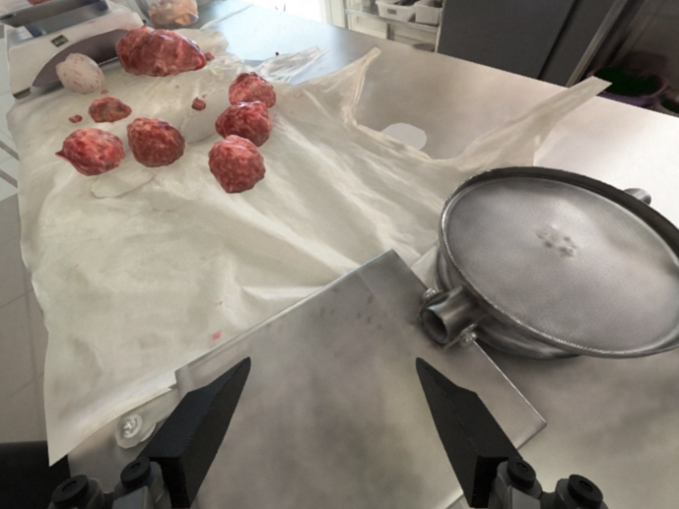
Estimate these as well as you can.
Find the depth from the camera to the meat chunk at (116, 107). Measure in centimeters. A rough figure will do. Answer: Looks like 47 cm.
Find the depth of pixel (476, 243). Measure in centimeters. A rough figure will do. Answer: Looks like 19 cm.
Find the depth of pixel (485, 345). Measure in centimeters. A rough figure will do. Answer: Looks like 21 cm.
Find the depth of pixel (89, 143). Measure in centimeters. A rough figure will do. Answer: Looks like 38 cm.
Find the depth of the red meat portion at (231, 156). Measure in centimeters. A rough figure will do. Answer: Looks like 31 cm.
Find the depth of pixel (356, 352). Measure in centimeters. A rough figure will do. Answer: Looks like 19 cm.
